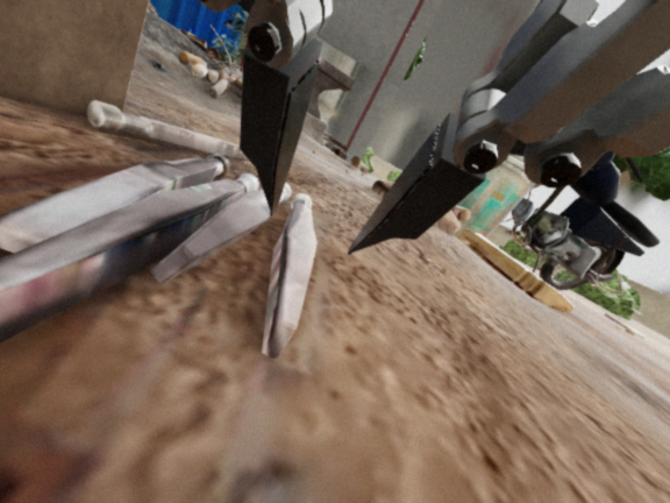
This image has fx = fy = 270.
The range from the camera to point x=173, y=224 is 0.097 m.
The tapered bar at x=300, y=239 sits deeper in the scene than point x=403, y=229, by 0.069 m.
Measured from the camera, point x=342, y=250 is 0.234 m away.
